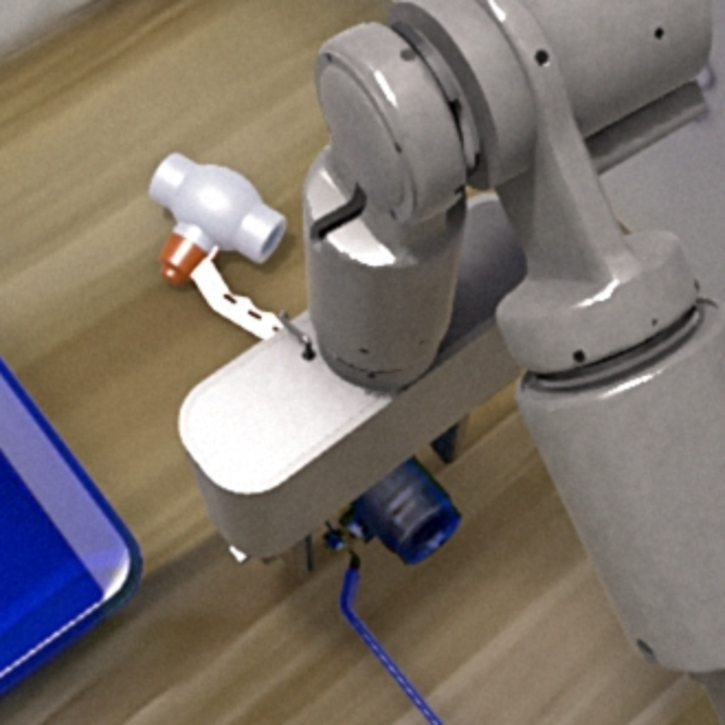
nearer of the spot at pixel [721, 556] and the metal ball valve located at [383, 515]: the spot at pixel [721, 556]
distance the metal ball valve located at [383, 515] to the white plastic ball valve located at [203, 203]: 7.7 inches
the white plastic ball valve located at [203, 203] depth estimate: 28.8 inches
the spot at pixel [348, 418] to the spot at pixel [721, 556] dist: 6.0 inches
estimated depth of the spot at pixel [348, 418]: 19.8 inches
